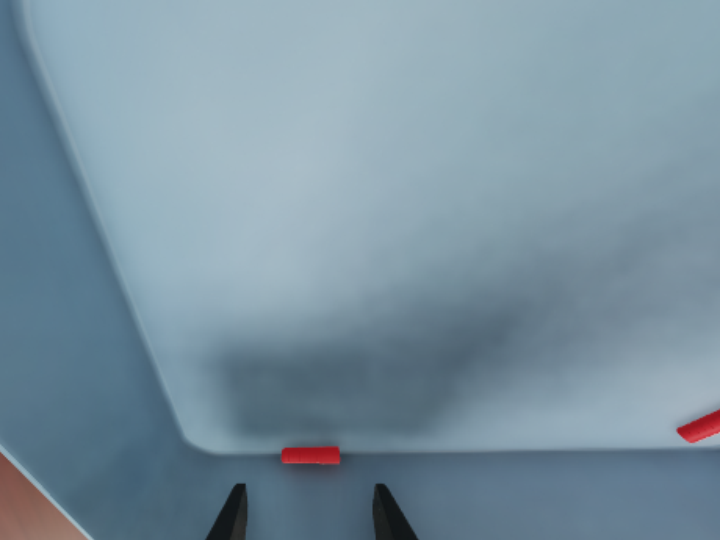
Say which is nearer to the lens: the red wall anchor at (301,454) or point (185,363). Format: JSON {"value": "point (185,363)"}
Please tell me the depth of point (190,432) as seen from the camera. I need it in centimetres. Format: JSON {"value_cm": 11.6}
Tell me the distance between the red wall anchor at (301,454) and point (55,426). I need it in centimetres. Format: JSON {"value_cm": 9.3}
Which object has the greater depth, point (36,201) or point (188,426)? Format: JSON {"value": "point (188,426)"}
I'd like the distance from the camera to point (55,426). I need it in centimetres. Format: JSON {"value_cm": 5.8}
